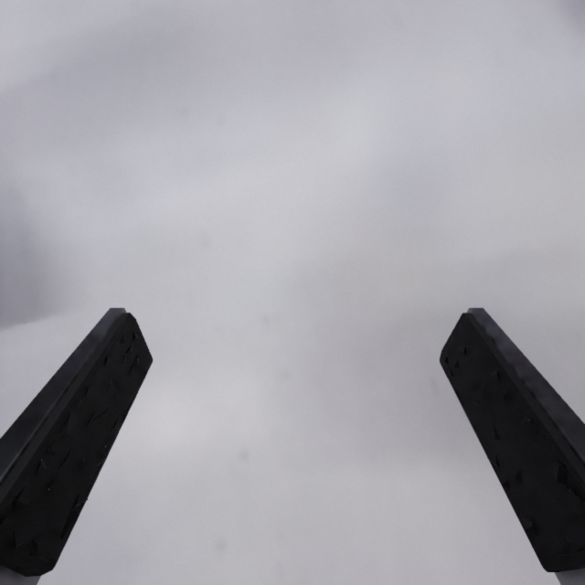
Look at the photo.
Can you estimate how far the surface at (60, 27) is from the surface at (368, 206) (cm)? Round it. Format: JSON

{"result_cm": 28}

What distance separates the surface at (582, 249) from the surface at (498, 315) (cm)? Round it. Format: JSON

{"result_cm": 7}

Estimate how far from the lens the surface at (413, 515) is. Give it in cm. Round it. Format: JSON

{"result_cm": 17}

